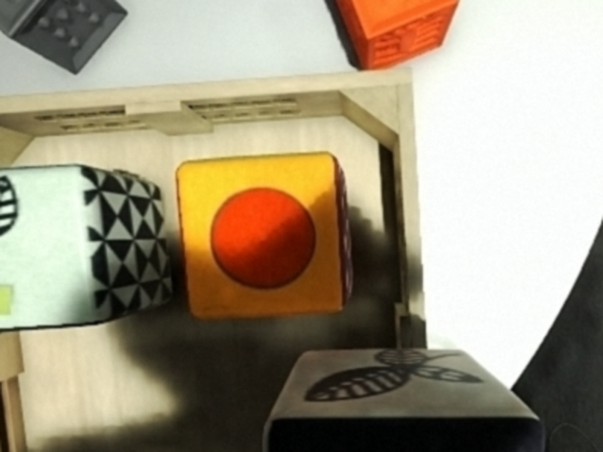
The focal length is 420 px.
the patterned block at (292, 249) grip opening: 8.1 centimeters.
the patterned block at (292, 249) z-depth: 20.1 centimeters.
